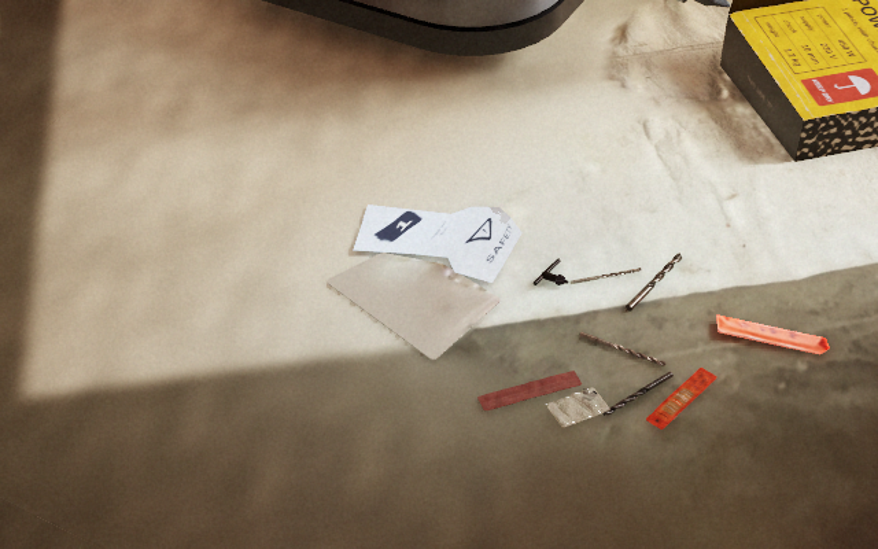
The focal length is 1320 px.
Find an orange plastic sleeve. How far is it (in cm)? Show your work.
Location: (752, 332)
Endpoints: (717, 323), (829, 347)
Size in pixels = √((829 - 717)² + (347 - 323)²) = 115 px
Real size ≈ 12.9 cm
Distance = focal length · real size / size in pixels = 1320 · 12.9 / 115 = 148.1 cm
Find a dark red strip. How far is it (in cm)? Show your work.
Location: (498, 402)
Endpoints: (480, 404), (577, 377)
Size in pixels = √((577 - 480)² + (404 - 377)²) = 101 px
Real size ≈ 11.7 cm
Distance = focal length · real size / size in pixels = 1320 · 11.7 / 101 = 152.9 cm
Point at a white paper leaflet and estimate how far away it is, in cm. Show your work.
Location: (480, 228)
Endpoints: (365, 214), (512, 249)
Size in pixels = √((512 - 365)² + (249 - 214)²) = 151 px
Real size ≈ 19.8 cm
Distance = focal length · real size / size in pixels = 1320 · 19.8 / 151 = 173.1 cm
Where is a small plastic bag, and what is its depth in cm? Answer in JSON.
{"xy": [563, 415], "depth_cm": 143.9}
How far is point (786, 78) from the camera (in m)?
1.790
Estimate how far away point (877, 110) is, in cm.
175.7
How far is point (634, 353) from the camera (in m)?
1.511
